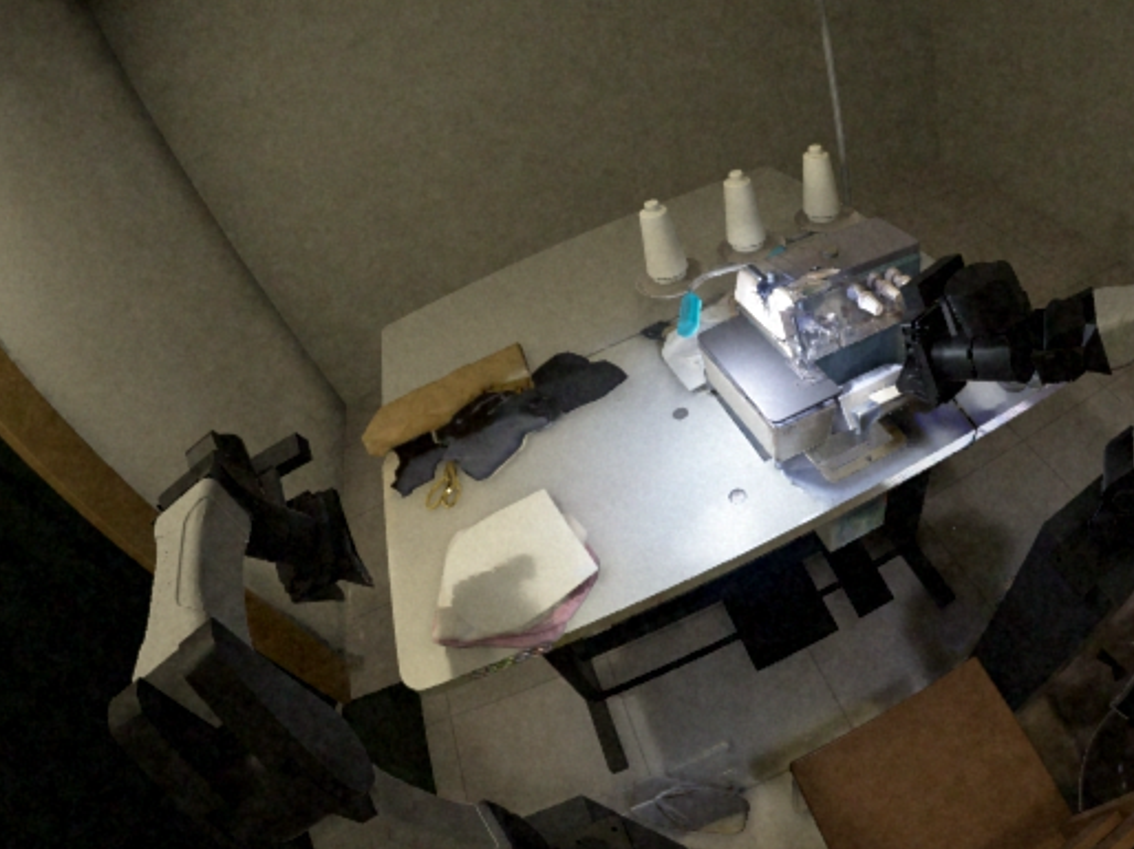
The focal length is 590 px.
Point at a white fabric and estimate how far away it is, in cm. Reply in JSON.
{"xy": [519, 572], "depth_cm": 76.1}
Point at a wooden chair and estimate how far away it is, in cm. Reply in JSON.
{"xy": [985, 823], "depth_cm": 60.1}
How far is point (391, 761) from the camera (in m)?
1.427
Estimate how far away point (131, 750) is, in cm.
21.6
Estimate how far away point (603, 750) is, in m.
1.272
